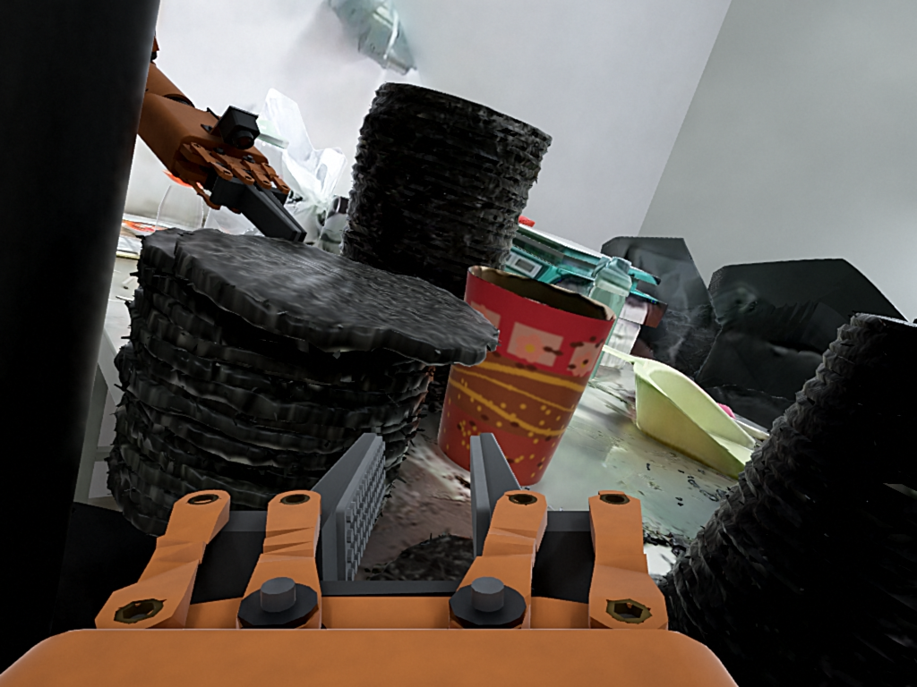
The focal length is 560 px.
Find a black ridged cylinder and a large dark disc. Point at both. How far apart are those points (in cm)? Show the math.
Black ridged cylinder: pixel (369, 319), depth ≈ 28.9 cm
Large dark disc: pixel (195, 325), depth ≈ 31.2 cm
Difference in the image plane ≈ 10.0 cm
Depth difference = 31.2 - 28.9 = 2.3 cm
Total distance = sqrt(difference in the image plane^2 + depth difference^2) = sqrt(10.0^2 + 2.3^2) = 10.3 cm
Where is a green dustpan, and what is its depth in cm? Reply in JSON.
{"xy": [682, 402], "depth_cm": 101.5}
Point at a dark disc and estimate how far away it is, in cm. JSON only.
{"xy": [255, 360], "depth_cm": 31.1}
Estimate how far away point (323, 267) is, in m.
0.39
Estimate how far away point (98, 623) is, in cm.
7.4
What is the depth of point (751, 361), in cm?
134.9
